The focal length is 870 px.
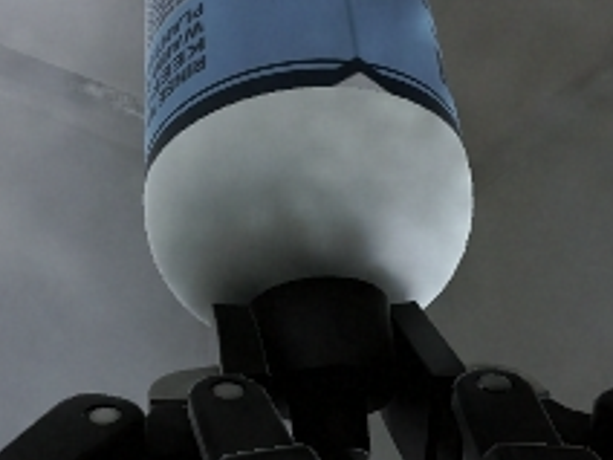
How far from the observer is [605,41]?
1.051 ft

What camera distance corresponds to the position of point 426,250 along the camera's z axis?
160mm

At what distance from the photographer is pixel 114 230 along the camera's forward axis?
29.2 cm

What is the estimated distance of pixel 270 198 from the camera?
0.489 ft

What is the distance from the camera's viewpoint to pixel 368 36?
16.5 cm

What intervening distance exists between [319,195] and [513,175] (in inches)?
8.71

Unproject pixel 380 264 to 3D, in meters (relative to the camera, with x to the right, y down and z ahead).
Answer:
(0.012, 0.006, 0.157)

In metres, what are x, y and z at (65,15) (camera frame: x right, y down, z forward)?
(-0.082, -0.072, 0.285)

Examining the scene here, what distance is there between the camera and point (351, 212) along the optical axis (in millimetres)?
150

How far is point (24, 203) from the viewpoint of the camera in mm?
274

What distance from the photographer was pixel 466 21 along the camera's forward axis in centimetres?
30.7

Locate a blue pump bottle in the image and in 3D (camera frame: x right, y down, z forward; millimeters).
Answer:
(267, 180), at (-7, -8, 149)
